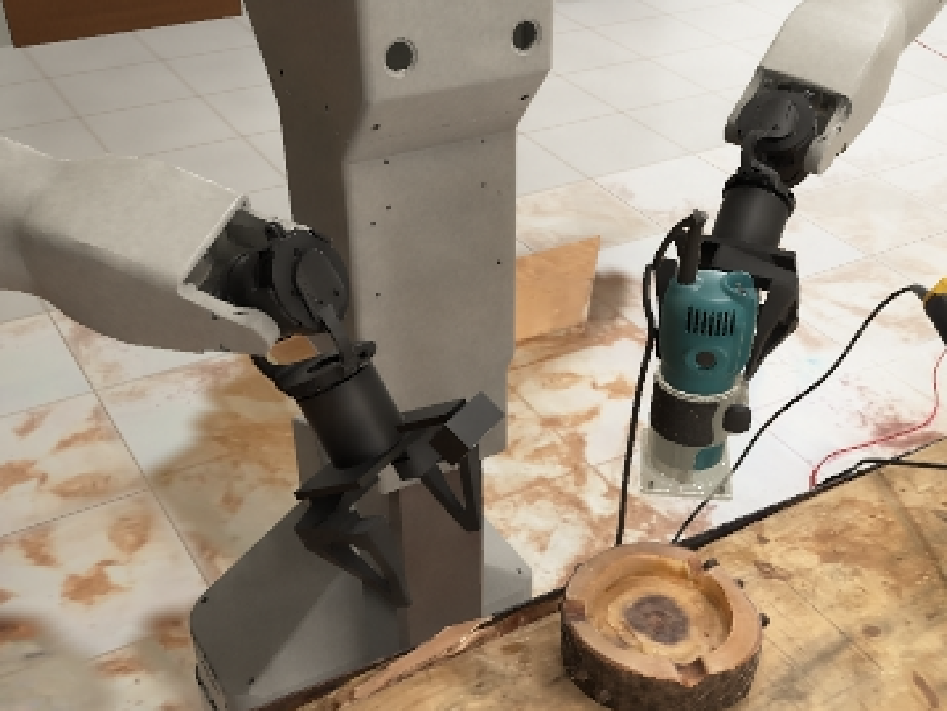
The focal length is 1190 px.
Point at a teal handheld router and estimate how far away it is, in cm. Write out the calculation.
Position in the image: (691, 389)
Edges: (690, 498), (707, 269)
Apparent span = √((707 - 690)² + (498 - 269)²) = 230 px
Actual span ≈ 19.2 cm
Depth = focal length · actual span / apparent span = 1190 · 19.2 / 230 = 99.3 cm
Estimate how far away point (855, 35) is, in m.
1.015
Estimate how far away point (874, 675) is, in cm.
93.6
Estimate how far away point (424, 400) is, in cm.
126.2
